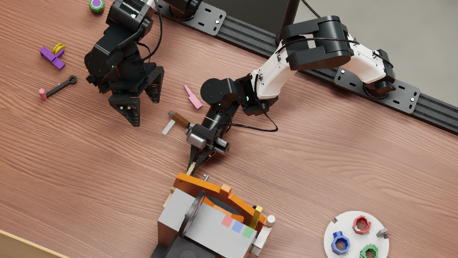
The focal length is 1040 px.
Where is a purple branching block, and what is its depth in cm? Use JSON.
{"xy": [56, 63], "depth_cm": 242.8}
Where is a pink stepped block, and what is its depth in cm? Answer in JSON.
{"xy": [193, 101], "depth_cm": 243.0}
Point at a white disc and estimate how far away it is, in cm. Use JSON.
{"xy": [352, 239], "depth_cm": 235.4}
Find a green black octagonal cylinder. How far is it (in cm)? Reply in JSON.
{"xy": [99, 12], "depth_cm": 246.3}
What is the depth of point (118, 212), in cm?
234.7
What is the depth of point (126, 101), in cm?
214.5
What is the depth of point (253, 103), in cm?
226.6
